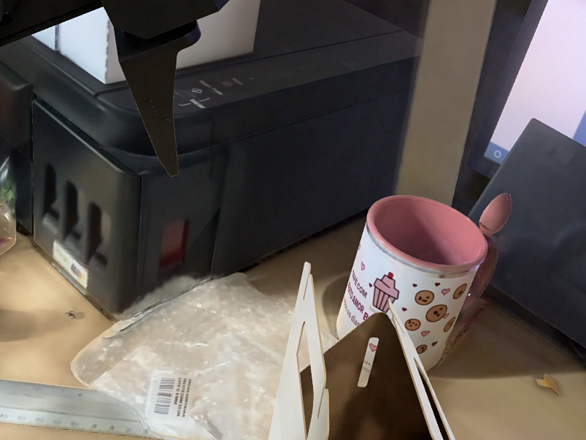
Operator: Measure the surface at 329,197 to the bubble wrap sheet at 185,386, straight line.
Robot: 227 millimeters.
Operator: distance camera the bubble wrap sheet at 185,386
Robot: 457 millimeters.
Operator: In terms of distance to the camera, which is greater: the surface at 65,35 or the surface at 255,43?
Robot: The surface at 255,43.
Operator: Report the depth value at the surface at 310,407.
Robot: 356 millimeters.
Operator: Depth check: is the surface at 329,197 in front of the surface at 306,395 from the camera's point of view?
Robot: No.
